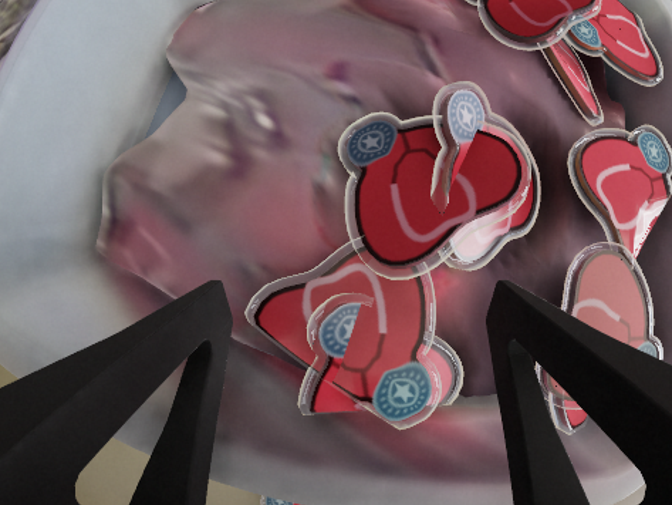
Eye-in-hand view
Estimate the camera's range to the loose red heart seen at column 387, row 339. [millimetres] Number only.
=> 95
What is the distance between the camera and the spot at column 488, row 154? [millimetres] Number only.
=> 92
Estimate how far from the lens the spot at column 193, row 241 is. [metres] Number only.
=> 0.132
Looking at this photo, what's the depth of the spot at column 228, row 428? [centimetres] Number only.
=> 8.9
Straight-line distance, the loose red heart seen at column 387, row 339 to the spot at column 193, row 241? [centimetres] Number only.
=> 8.4
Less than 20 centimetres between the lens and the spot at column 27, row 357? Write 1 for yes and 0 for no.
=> 1
